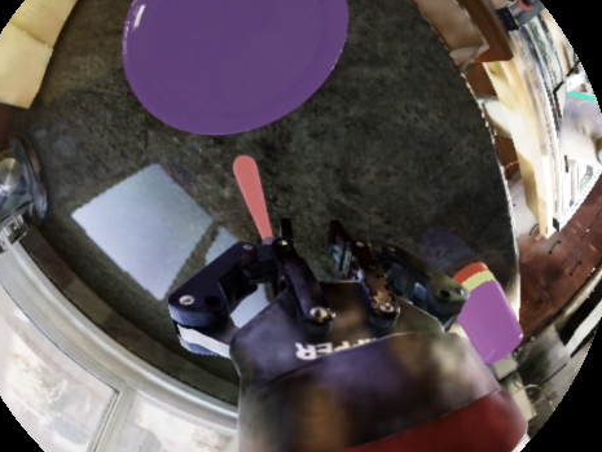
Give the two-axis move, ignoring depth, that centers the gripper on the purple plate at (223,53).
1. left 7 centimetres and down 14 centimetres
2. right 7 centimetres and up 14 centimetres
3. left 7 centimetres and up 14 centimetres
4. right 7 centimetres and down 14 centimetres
3. left 7 centimetres and up 14 centimetres
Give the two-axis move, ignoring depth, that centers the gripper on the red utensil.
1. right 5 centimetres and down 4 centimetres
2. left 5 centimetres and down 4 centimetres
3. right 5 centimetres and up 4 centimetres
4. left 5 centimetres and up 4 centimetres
4. left 5 centimetres and up 4 centimetres
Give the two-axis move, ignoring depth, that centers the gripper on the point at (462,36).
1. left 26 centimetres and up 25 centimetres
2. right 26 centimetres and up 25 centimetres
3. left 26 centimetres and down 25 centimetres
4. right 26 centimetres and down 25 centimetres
2. right 26 centimetres and up 25 centimetres
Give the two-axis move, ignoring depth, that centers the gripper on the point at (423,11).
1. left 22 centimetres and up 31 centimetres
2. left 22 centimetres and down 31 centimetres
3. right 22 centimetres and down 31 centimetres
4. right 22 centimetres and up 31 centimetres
4. right 22 centimetres and up 31 centimetres
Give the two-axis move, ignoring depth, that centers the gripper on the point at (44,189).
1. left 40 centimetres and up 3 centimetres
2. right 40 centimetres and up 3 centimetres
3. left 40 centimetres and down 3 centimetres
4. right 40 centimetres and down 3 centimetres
1. left 40 centimetres and up 3 centimetres
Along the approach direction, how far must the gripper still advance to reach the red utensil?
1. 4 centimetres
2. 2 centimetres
1. 4 centimetres
